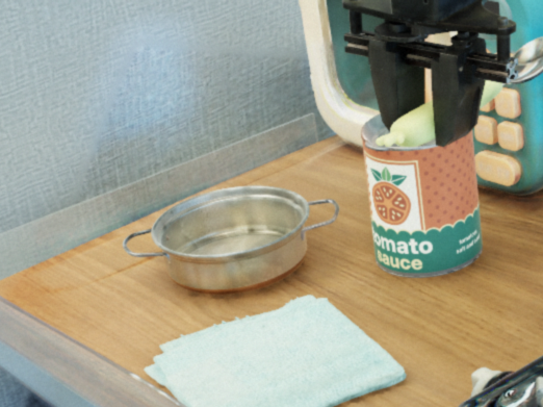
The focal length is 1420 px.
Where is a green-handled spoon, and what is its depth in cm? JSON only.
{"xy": [412, 131], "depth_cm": 71.8}
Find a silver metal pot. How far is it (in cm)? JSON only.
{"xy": [213, 230], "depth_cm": 92.5}
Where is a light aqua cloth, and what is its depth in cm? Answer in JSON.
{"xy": [283, 371], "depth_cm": 75.5}
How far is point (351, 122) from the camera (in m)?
1.018
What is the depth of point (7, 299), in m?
0.900
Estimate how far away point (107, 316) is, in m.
0.857
